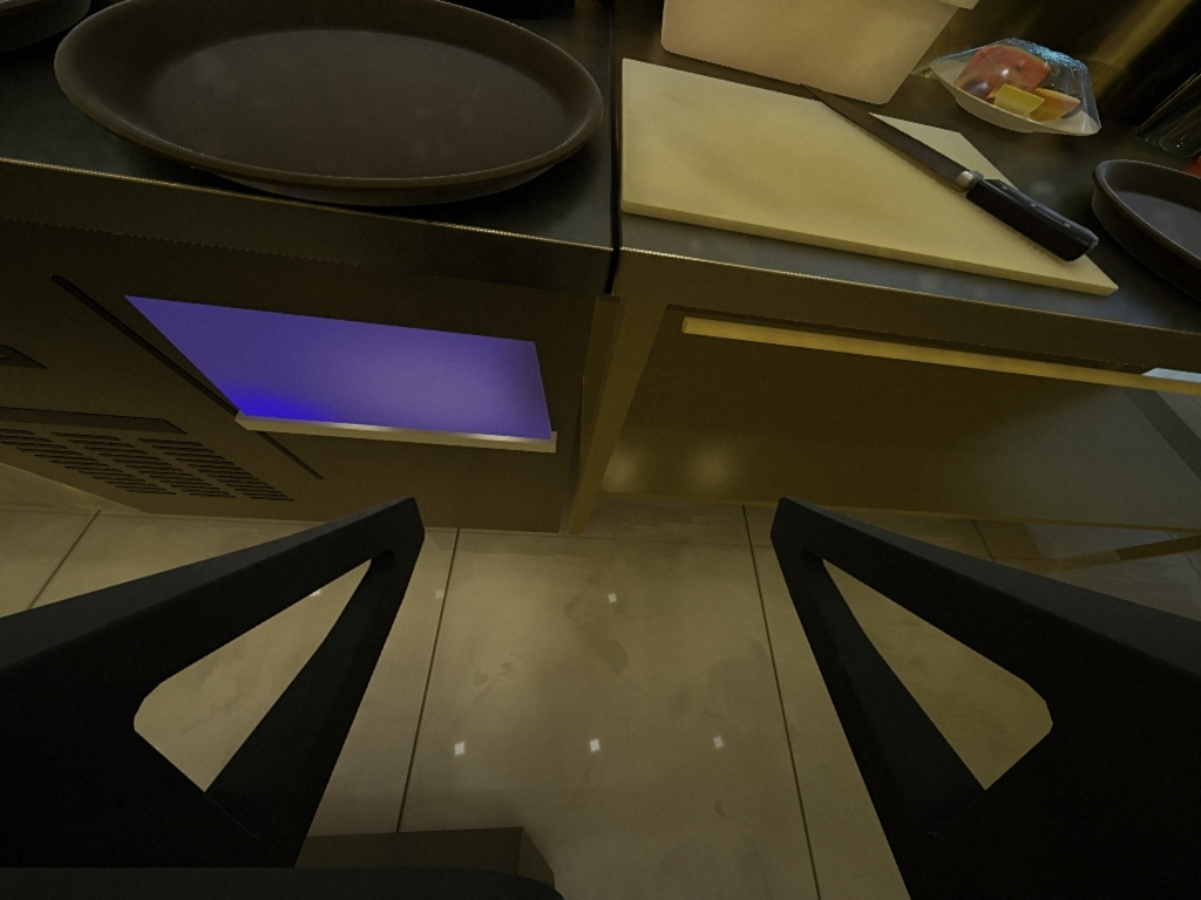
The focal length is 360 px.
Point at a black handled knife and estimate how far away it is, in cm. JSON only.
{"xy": [1043, 229], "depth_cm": 31.5}
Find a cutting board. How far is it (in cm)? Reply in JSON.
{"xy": [750, 150], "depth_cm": 33.4}
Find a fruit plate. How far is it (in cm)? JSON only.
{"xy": [1038, 96], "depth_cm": 47.1}
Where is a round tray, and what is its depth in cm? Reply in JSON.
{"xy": [326, 74], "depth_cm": 29.3}
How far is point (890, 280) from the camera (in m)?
0.276
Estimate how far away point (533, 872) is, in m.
0.560
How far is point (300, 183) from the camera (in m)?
0.189
